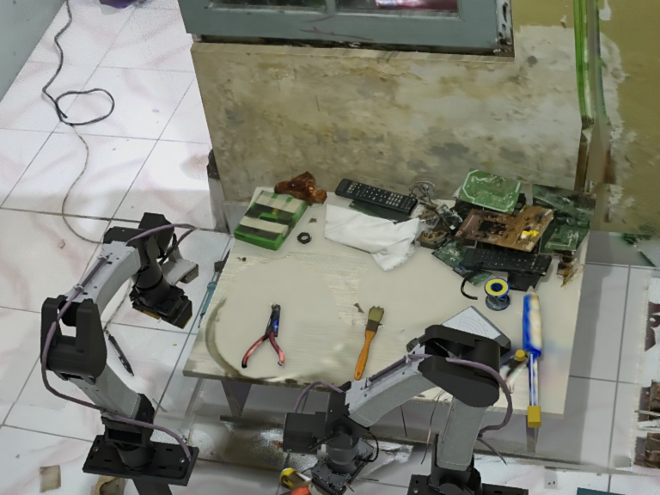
Query: How far back from the lens is the white cloth rag at [388, 241]? In m, please. Tell me briefly.
Result: About 2.63 meters.
Query: So how far away from us is point [540, 187] in this picture? In m, please. Tell me briefly.
Result: Looks like 2.60 meters.
Query: Looking at this photo, what's the depth of the flat green circuit board at [456, 253]? In m, please. Tell me briefly.
Result: Estimated at 2.60 meters.
Query: Is the small green circuit board at [561, 238] or point [88, 366] the nearer one? Tell me briefly.
Result: Point [88, 366].
Query: How much more distant from the viewpoint is the green box at [280, 210] than point [48, 308]? In m, please. Tell me briefly.
Result: Estimated 0.72 meters.
Query: How far is the light green circuit board at [473, 185] from me, looking through this camera? In m, please. Tell me briefly.
Result: Somewhere near 2.62 meters.
Query: Need depth of the dark green circuit board at [582, 199] from the camera. In m, please. Tell me briefly.
Result: Somewhere near 2.59 meters.
